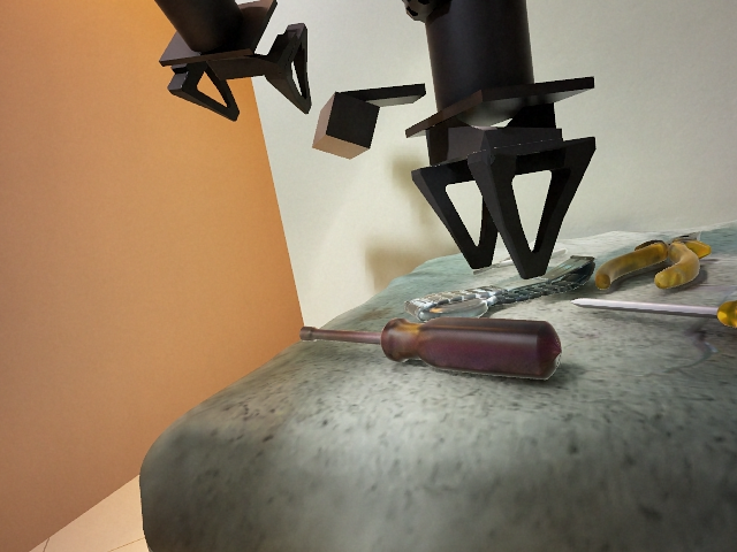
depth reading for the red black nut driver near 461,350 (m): 0.18
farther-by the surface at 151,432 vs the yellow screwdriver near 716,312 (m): 1.60
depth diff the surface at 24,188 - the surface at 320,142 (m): 1.20
